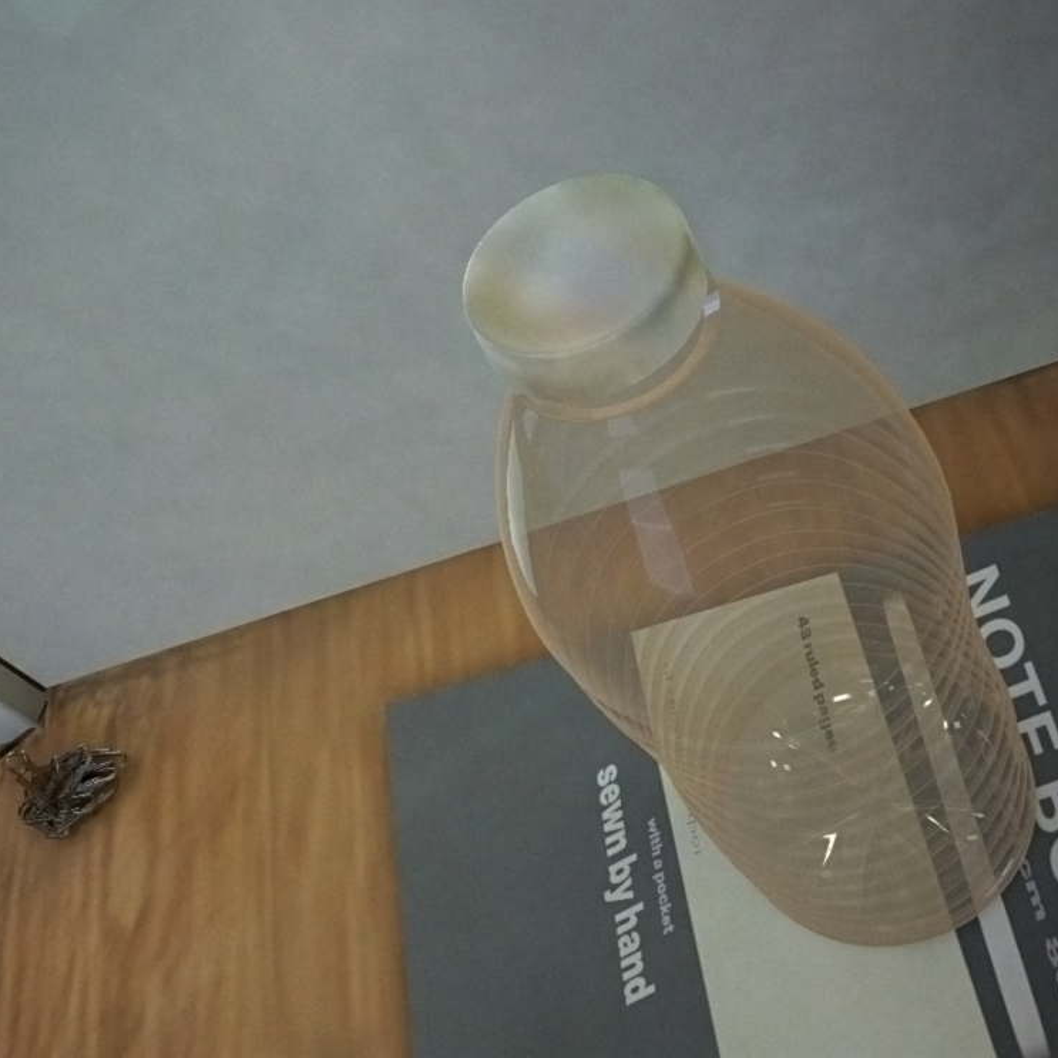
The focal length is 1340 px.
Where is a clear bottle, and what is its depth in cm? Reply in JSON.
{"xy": [839, 731], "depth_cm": 19.8}
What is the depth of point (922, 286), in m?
0.327
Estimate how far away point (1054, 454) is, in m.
0.340
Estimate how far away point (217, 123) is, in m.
0.272
